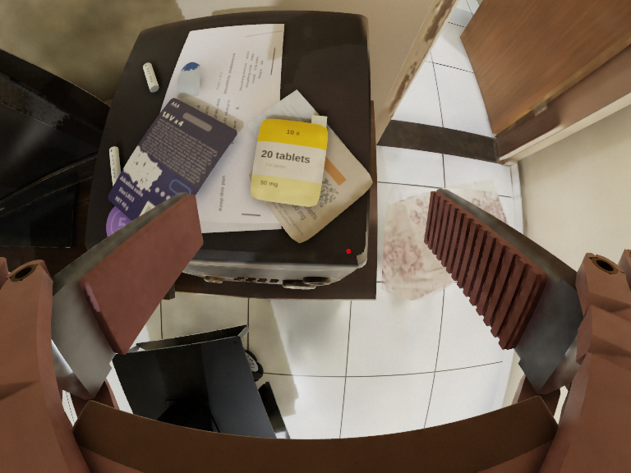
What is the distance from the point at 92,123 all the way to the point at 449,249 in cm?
41.1

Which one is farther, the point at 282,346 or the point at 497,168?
the point at 497,168

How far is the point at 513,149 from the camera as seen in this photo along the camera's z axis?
1064mm

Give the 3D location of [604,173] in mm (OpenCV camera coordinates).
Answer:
(1035, -225, 583)

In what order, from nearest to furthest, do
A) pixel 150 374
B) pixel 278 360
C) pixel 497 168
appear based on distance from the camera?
pixel 150 374 < pixel 278 360 < pixel 497 168

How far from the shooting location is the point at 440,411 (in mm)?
1096

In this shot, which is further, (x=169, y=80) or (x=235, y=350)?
(x=235, y=350)

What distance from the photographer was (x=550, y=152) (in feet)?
2.871

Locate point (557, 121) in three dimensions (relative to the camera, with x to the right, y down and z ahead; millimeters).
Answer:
(974, -465, 742)

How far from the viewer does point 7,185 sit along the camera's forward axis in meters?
0.302

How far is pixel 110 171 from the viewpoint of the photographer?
226 mm

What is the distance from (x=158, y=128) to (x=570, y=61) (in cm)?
126.1

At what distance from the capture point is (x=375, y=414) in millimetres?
1095

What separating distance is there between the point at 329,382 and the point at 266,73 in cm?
119.0

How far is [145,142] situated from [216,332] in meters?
0.907

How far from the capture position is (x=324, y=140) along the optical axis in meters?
0.219

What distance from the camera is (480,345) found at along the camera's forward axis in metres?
1.124
